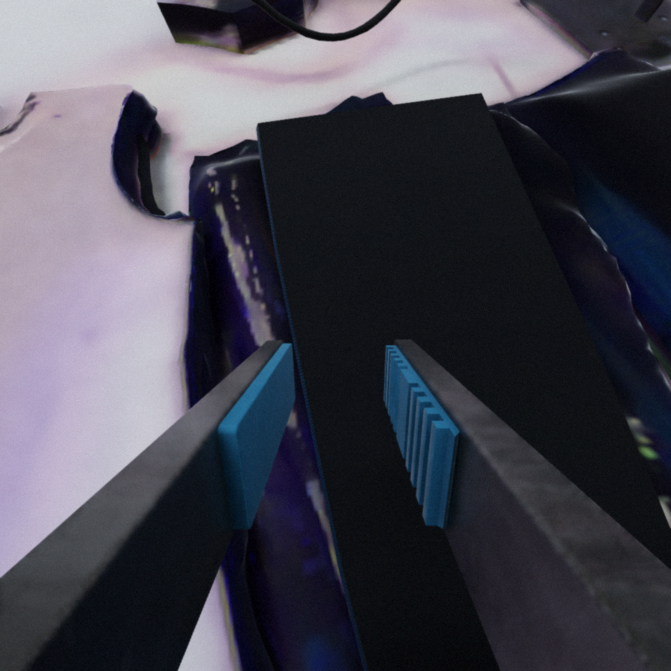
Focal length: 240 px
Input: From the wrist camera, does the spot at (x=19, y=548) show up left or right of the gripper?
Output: Left
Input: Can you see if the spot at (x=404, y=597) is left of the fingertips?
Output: No
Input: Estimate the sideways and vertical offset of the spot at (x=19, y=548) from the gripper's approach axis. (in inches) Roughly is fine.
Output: 8 inches left, 5 inches down
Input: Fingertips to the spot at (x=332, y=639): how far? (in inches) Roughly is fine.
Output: 7 inches
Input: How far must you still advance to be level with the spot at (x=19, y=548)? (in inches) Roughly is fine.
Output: 1 inch
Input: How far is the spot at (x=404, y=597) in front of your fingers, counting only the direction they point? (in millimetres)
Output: 19 millimetres
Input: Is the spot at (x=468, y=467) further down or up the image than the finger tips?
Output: Down
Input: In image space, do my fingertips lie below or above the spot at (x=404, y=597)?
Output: Above
